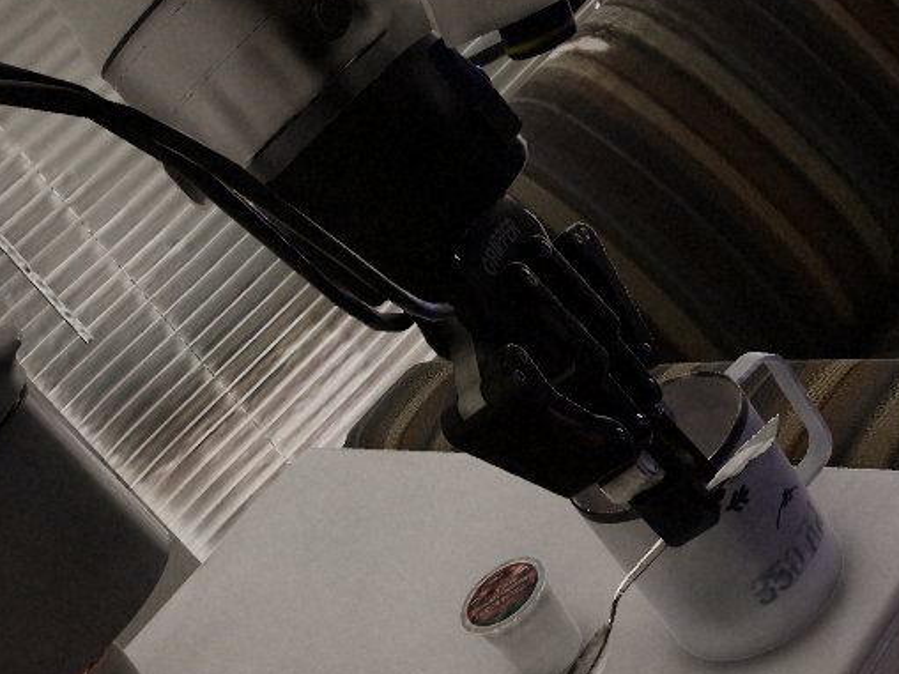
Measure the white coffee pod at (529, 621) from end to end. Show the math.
Physical span ~ 6.2 cm
Opposite edges: (484, 576), (571, 663)
Span in the image = sqrt((571 - 484)**2 + (663 - 576)**2) = 123 px
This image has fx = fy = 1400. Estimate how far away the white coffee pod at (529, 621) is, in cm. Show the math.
Distance from the camera = focal length * physical span / span in the image = 1400 * 6.2 / 123 = 70.6 cm
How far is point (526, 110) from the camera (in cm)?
113.0
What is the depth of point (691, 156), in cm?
114.2
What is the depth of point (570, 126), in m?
1.122
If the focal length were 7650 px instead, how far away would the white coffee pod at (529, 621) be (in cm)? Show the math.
Distance from the camera = focal length * physical span / span in the image = 7650 * 6.2 / 123 = 385.6 cm
